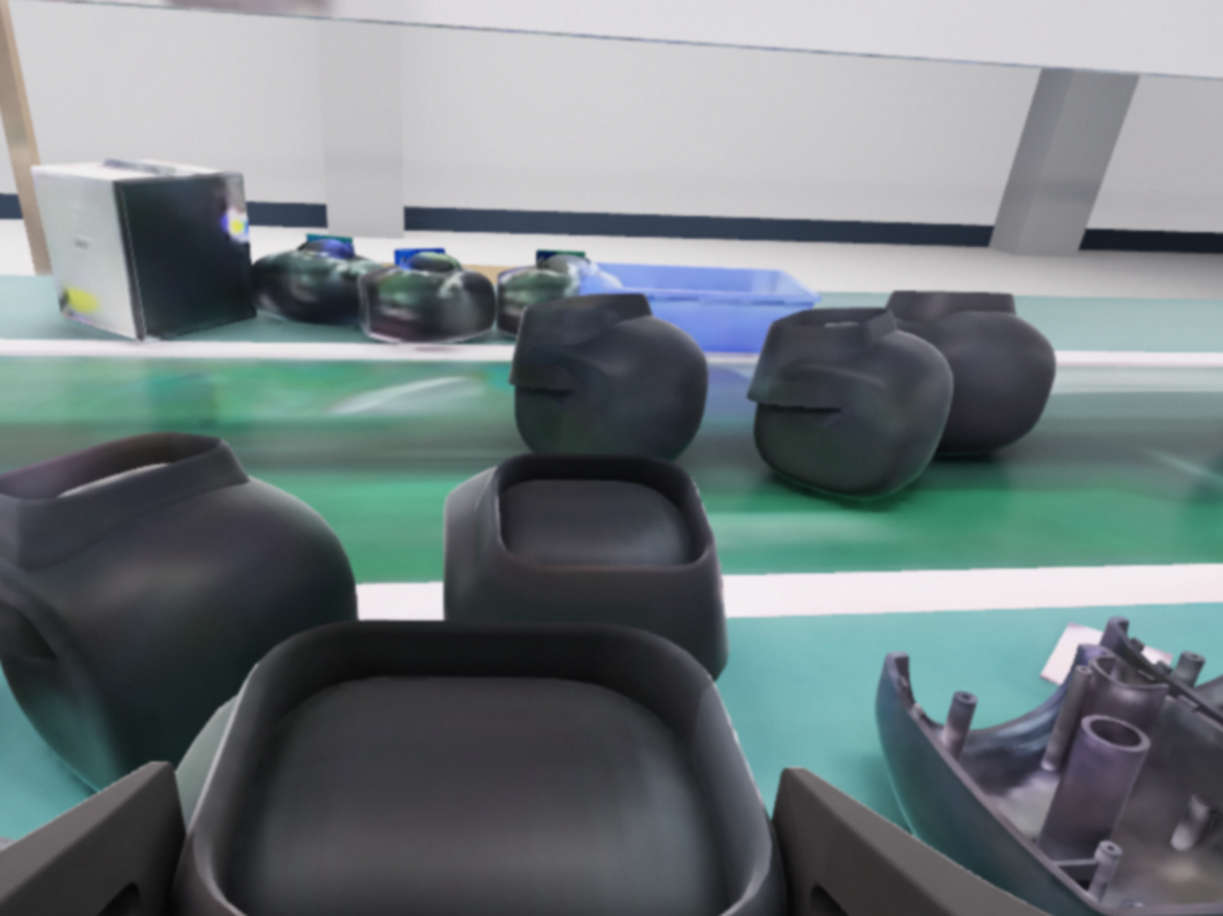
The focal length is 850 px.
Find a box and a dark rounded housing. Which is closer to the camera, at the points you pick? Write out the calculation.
Box: pixel (129, 223), depth ≈ 72.5 cm
Dark rounded housing: pixel (817, 427), depth ≈ 54.4 cm
Comparison: 54.4 < 72.5
Closer: dark rounded housing
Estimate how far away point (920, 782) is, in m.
0.277
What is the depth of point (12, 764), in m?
0.321
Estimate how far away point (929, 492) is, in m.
0.585
